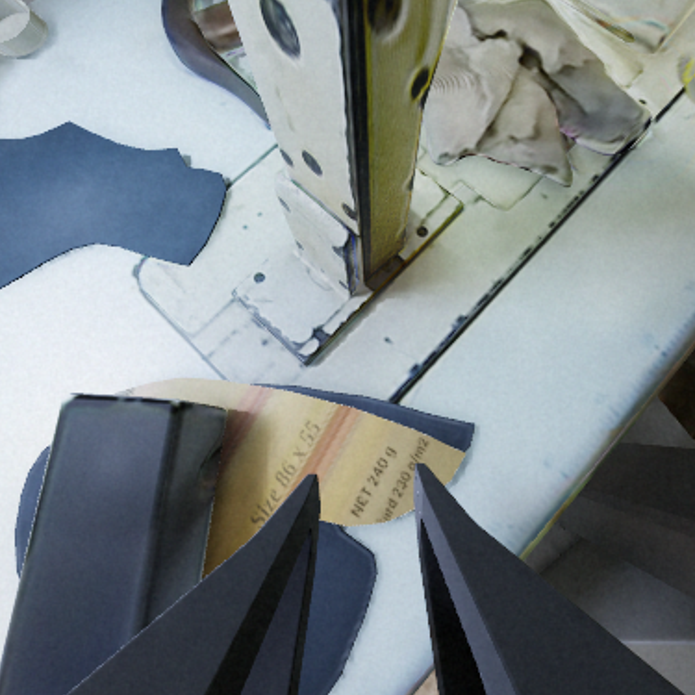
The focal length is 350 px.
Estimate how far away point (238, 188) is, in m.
0.23
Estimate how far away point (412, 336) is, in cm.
21.4
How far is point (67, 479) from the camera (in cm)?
14.6
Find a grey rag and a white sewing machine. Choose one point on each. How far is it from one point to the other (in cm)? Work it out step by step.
Grey rag: at (497, 101), depth ≈ 21.7 cm
White sewing machine: at (288, 293), depth ≈ 21.0 cm
Gap in the image plane ≈ 17.6 cm
Depth gap = 21.7 - 21.0 = 0.7 cm
Total distance = √(gap in the image plane² + depth gap²) = √(17.6² + 0.7²) = 17.6 cm
